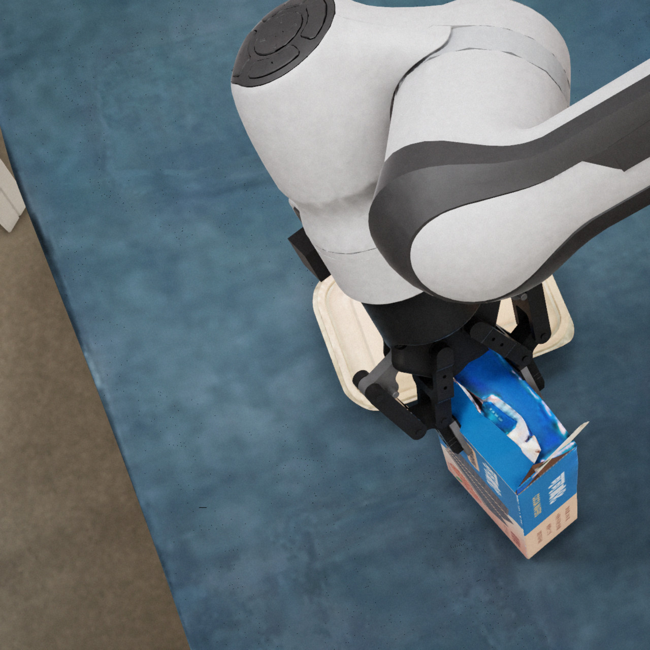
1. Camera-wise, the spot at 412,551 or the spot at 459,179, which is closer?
spot at 459,179
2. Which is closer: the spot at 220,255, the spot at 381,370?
spot at 381,370
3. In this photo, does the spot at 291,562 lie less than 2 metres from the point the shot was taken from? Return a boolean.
True
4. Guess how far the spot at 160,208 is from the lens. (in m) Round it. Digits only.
1.5
